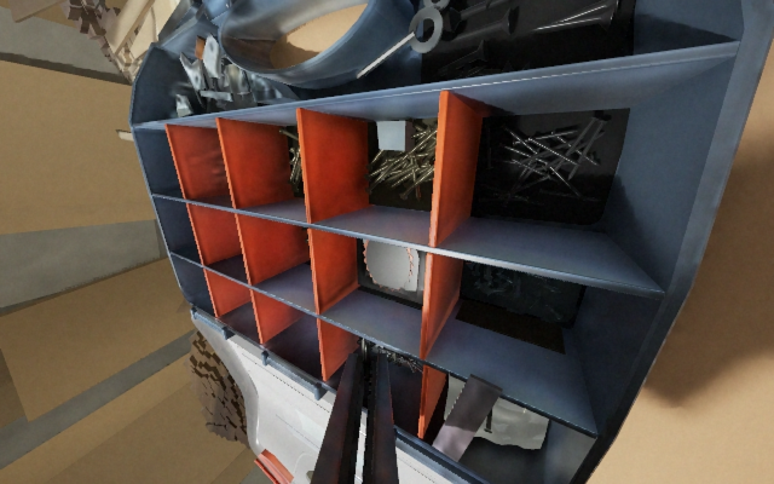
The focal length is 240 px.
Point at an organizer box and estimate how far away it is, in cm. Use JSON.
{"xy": [283, 315], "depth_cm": 17.8}
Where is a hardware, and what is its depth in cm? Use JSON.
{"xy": [521, 182], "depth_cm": 10.6}
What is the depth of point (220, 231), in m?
0.18
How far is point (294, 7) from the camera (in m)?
0.13
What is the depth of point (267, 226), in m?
0.15
